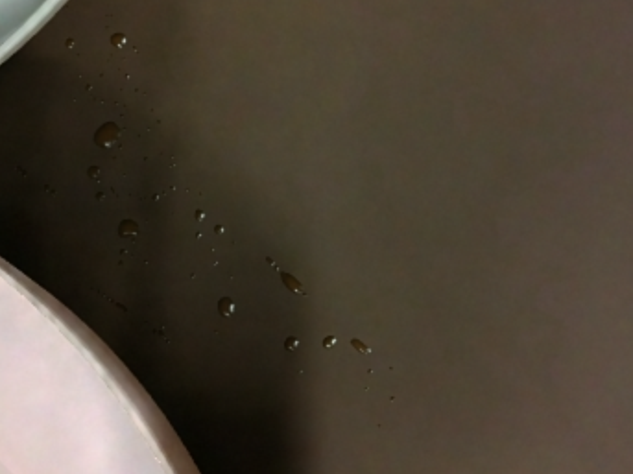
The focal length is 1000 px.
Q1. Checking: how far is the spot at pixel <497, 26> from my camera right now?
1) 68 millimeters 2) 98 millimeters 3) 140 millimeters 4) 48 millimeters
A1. 3

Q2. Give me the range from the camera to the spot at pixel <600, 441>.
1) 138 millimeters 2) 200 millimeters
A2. 1

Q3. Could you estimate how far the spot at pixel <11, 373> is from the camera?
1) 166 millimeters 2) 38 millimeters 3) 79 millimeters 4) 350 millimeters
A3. 1

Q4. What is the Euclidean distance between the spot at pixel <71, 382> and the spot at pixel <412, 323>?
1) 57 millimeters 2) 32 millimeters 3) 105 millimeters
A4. 1

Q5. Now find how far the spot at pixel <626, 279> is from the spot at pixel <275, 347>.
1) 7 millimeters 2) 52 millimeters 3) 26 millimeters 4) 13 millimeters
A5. 2

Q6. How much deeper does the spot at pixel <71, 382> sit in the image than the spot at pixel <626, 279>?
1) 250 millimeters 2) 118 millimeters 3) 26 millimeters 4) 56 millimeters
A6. 3

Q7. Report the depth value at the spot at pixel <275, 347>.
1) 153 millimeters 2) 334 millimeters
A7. 1

